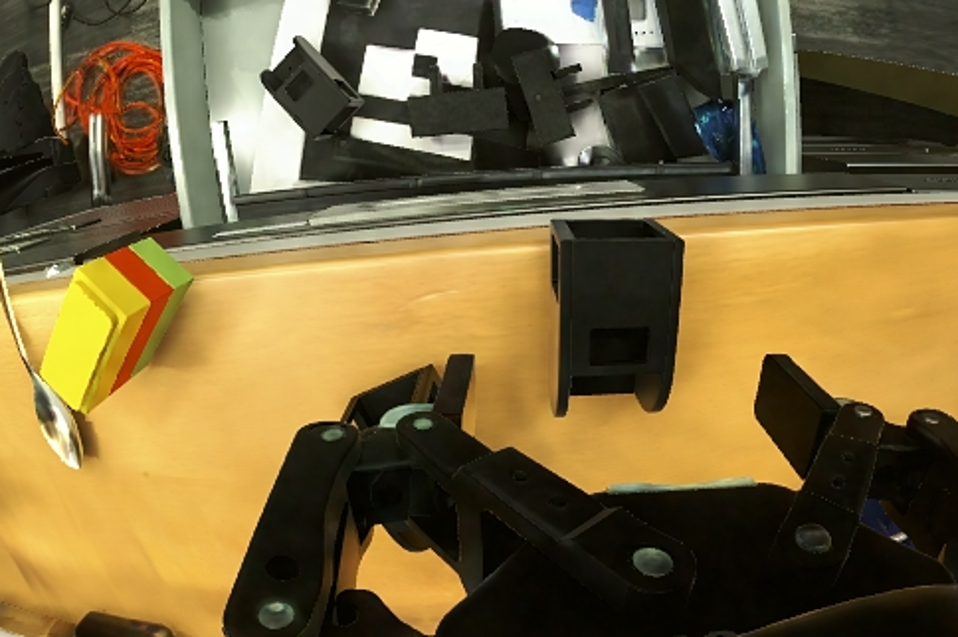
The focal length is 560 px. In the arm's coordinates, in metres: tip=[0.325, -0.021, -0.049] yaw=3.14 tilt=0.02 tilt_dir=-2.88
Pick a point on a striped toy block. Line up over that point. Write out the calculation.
Striped toy block: pixel (97, 287)
Going straight down, the gripper lands at: (593, 319)
Error right in the image ≈ -0.197 m
Error up in the image ≈ 0.016 m
Image right, in the arm's axes = (cos(yaw), sin(yaw)) = (cos(3.14), sin(3.14)) = (-1.000, 0.002)
Image up, in the arm's axes = (-sin(yaw), cos(yaw)) = (-0.002, -1.000)
Move = error right × image right + error up × image up = -0.197 × (-1.000, 0.002) + 0.016 × (-0.002, -1.000) = (0.197, -0.016) m
Goal = tip + move = (0.325, -0.021) + (0.197, -0.016) = (0.522, -0.037) m
Distance to move = √(0.197² + (-0.016)²) = 0.198 m
Lined up to begin with (within 0.02 m)? 0.198 ≥ 0.02, so no
